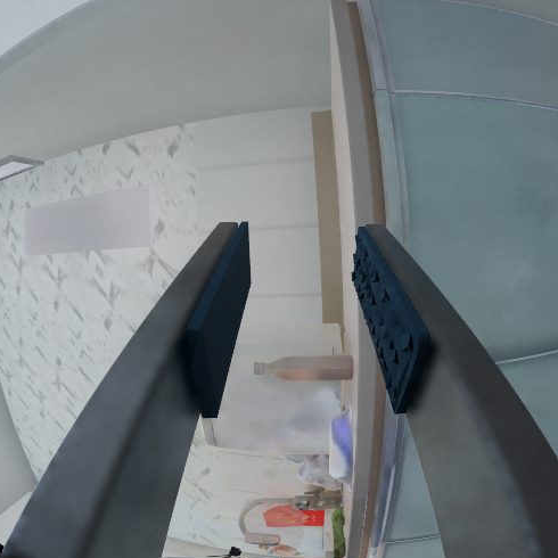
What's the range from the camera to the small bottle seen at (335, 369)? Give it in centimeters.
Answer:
49.3
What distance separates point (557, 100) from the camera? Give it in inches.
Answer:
12.2
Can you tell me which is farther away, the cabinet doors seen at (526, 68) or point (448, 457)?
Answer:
cabinet doors seen at (526, 68)
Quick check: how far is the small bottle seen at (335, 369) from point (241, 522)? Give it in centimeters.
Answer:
88.5
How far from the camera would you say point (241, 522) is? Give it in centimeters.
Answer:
92.4
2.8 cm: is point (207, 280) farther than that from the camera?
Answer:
Yes.
